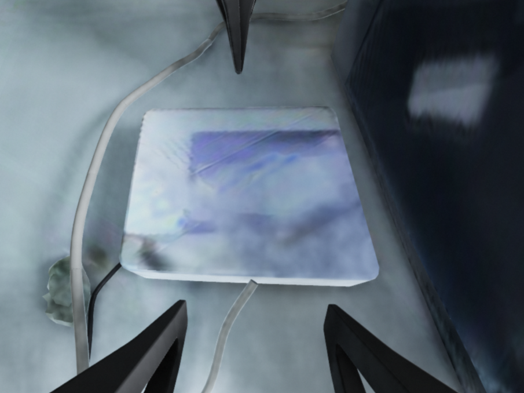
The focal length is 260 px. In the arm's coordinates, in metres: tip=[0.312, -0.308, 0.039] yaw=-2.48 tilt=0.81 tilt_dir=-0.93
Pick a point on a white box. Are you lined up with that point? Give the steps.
White box: pixel (219, 166)
Going straight down, the gripper lands at: (249, 315)
Error right in the picture ≈ -0.024 m
Error up in the picture ≈ 0.086 m
Picture right, in the arm's axes = (cos(yaw), sin(yaw)) = (cos(-2.48), sin(-2.48)) = (-0.789, -0.614)
Picture up, in the arm's axes = (-sin(yaw), cos(yaw)) = (0.614, -0.789)
Move = error right * picture right + error up * picture up = -0.024 * (-0.789, -0.614) + 0.086 * (0.614, -0.789) = (0.072, -0.053) m
Goal = tip + move = (0.312, -0.308) + (0.072, -0.053) = (0.384, -0.361) m
Length of the move = sqrt(0.072^2 + (-0.053)^2) = 0.089 m
Lined up (within 0.02 m)? 0.089 >= 0.02, so no
